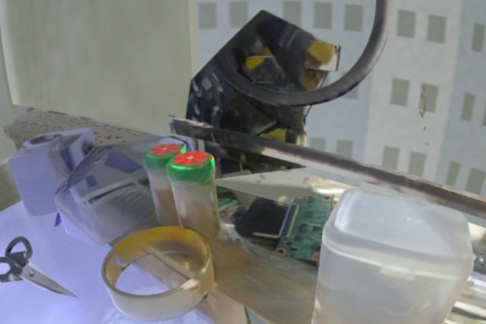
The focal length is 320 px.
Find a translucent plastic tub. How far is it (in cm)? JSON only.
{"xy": [418, 258], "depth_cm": 13.4}
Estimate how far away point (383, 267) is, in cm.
14.3
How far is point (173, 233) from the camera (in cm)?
25.9
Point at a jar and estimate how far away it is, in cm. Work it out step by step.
Position in the image: (189, 200)
Edges: (174, 198), (216, 194)
Apparent size = √((216 − 174)² + (198 − 194)²) = 42 px
Physical size ≈ 3.5 cm
Distance from the camera = focal length × physical size / apparent size = 320 × 3.5 / 42 = 26.7 cm
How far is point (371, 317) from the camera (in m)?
0.162
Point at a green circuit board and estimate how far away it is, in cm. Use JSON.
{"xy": [296, 239], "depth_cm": 25.7}
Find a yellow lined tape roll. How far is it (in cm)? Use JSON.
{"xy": [173, 239], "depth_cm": 26.3}
